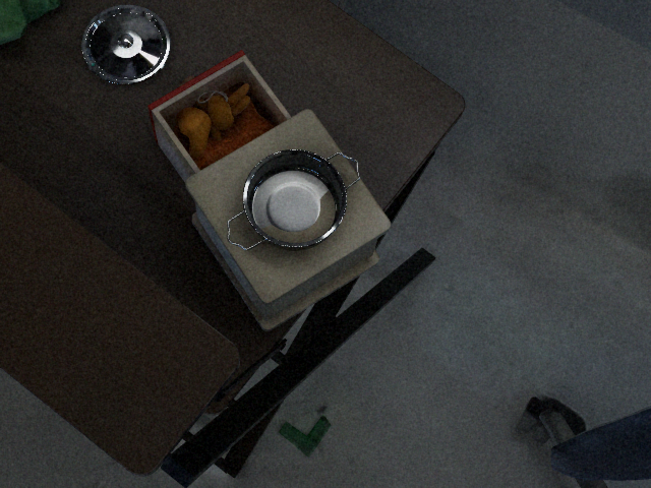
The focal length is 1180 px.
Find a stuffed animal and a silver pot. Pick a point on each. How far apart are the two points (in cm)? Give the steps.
Stuffed animal: at (216, 113), depth ≈ 119.7 cm
Silver pot: at (287, 175), depth ≈ 116.1 cm
Gap in the image plane ≈ 9.8 cm
Depth gap = 119.7 - 116.1 = 3.6 cm
Distance = √(gap in the image plane² + depth gap²) = √(9.8² + 3.6²) = 10.4 cm
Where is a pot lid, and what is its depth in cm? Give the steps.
Location: (140, 35)
Edges: (81, 44), (170, 44)
Apparent size = 170 - 81 = 89 px
True size ≈ 9.8 cm
Distance from the camera = focal length · true size / apparent size = 1180 · 9.8 / 89 = 129.9 cm
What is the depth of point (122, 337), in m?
1.085
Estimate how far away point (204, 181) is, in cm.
115.5
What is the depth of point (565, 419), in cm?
193.7
